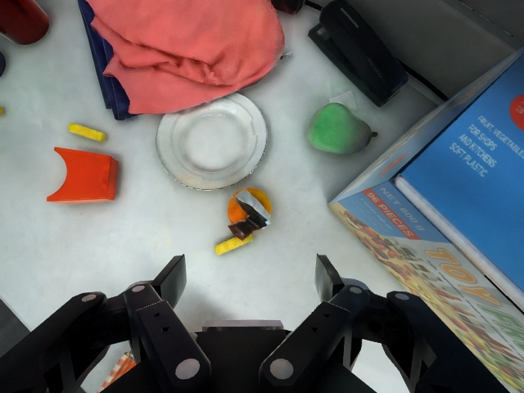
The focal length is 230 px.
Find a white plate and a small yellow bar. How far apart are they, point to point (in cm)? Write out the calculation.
White plate: at (215, 149), depth: about 33.4 cm
Small yellow bar: at (88, 132), depth: about 33.2 cm
Offset across the image: about 18.6 cm
Depth offset = 33.4 - 33.2 = 0.2 cm
Distance = sqrt(offset across the image^2 + depth offset^2) = sqrt(18.6^2 + 0.2^2) = 18.6 cm
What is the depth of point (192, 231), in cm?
32.1
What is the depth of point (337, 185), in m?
0.331
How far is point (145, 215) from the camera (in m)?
0.324
